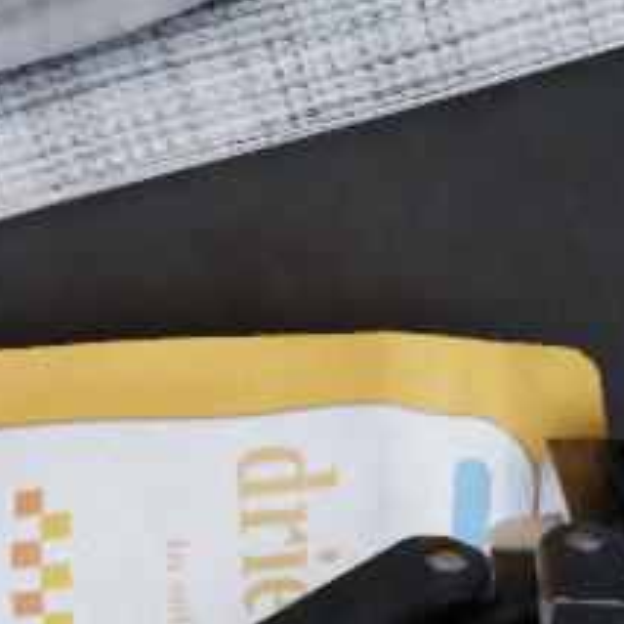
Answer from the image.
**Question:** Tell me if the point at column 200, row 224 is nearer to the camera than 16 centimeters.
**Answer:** no

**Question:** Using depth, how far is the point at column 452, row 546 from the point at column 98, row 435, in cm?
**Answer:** 8.4 centimeters

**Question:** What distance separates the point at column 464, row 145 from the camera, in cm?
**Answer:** 19.9 centimeters

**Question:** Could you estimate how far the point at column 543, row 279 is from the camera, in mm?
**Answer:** 204 millimeters

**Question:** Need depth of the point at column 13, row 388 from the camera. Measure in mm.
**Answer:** 185 millimeters

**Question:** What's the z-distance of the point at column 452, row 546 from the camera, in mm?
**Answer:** 120 millimeters

